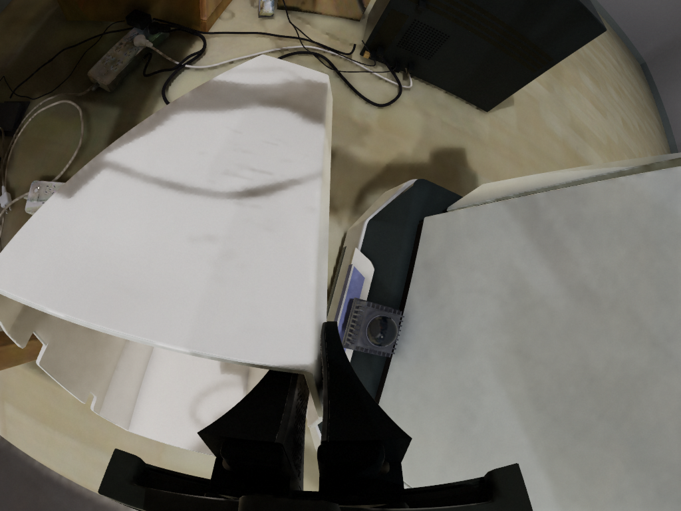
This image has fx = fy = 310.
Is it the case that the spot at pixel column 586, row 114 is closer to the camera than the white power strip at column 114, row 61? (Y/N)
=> N
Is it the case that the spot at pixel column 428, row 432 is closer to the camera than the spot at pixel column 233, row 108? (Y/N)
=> N
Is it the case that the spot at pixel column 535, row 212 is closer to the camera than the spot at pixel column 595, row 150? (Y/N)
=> Y
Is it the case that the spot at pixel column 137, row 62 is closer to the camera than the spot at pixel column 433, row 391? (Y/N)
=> N
